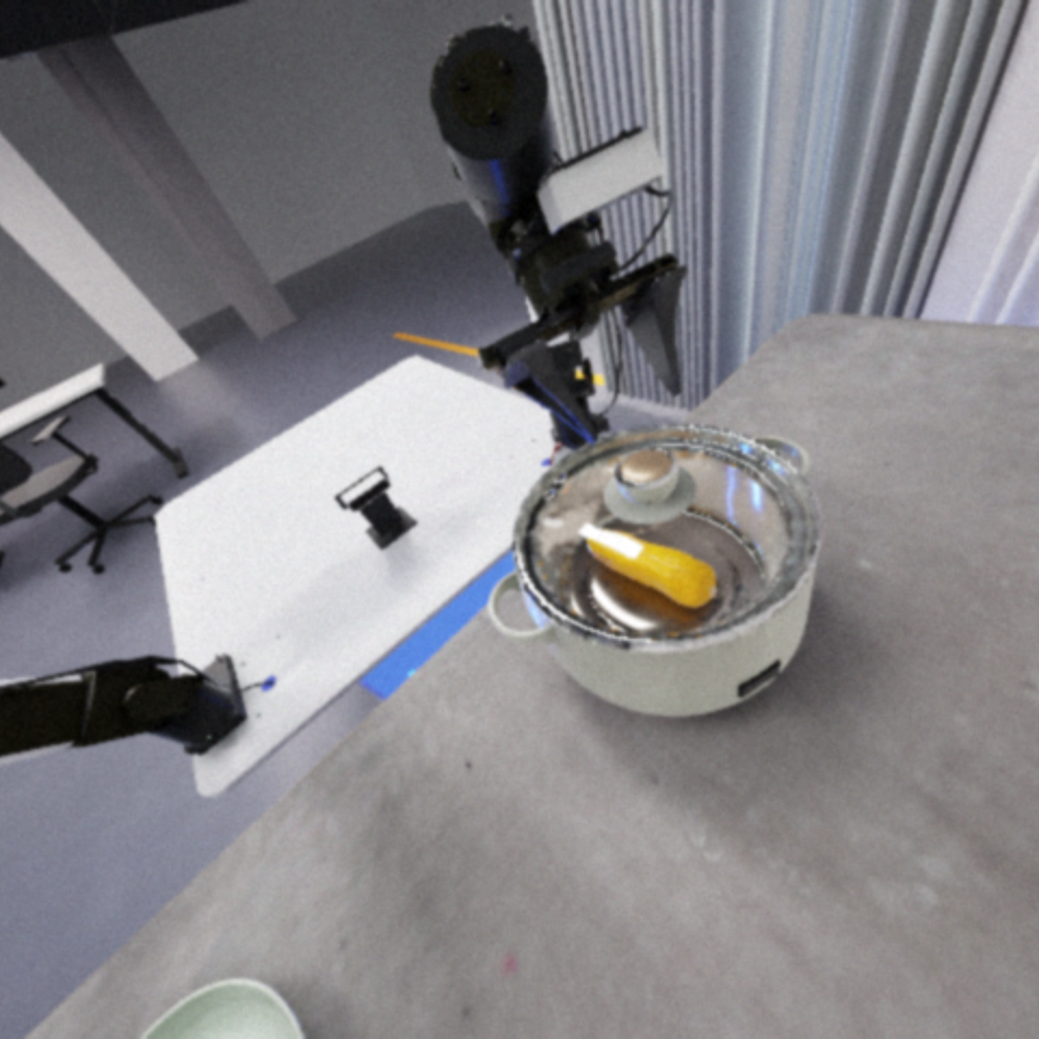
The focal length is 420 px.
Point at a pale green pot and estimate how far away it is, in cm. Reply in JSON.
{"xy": [622, 685], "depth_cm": 31.6}
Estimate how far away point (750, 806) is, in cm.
30.8
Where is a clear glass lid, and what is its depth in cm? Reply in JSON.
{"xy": [592, 535], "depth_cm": 32.0}
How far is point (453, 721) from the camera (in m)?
0.42
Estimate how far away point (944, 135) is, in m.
0.85
